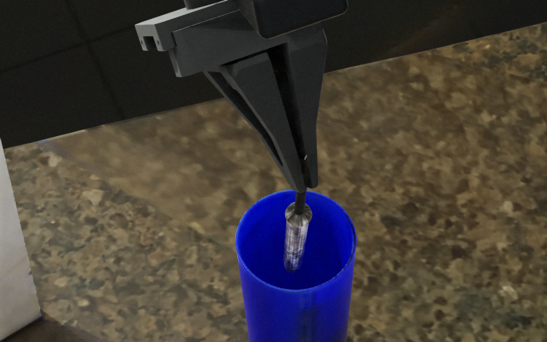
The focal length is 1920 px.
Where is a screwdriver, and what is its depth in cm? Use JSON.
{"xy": [303, 216], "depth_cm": 97.1}
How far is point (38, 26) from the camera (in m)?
2.460
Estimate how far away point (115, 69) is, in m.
2.418
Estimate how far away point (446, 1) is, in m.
2.469
